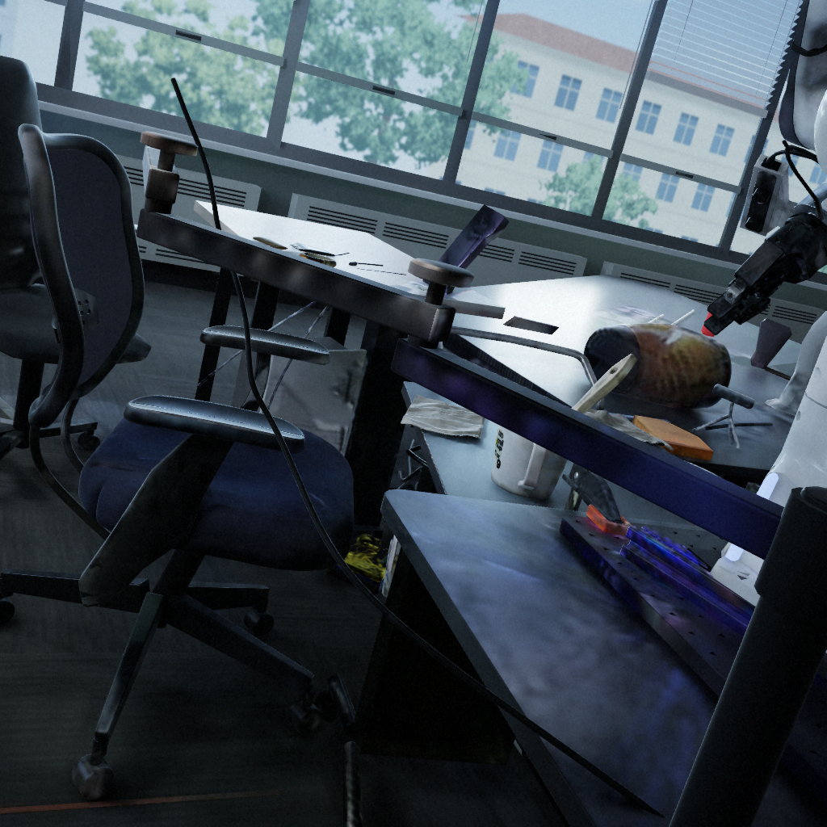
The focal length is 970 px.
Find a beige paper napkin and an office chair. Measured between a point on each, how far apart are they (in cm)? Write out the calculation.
Beige paper napkin: pixel (429, 411), depth: about 135.1 cm
Office chair: pixel (128, 484), depth: about 145.7 cm
Difference across the image: about 46.5 cm
Depth difference = 145.7 - 135.1 = 10.6 cm
Total distance = sqrt(difference across the image^2 + depth difference^2) = sqrt(46.5^2 + 10.6^2) = 47.7 cm
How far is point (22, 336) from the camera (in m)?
2.102
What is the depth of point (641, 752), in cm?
53.3
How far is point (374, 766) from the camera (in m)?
1.712
